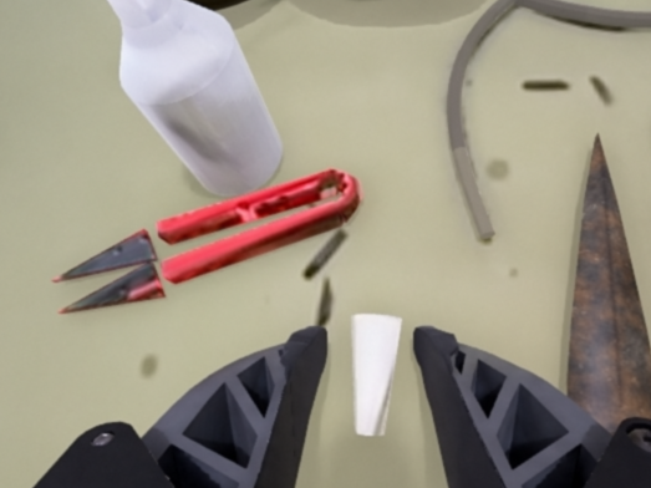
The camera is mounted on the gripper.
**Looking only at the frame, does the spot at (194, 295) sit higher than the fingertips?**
Yes.

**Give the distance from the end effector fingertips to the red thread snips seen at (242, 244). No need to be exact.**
0.06 m.

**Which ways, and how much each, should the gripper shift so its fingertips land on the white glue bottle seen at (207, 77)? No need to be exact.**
0.04 m left, 0.08 m up, 0.02 m forward.

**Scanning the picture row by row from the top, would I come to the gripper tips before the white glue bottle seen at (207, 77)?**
No.

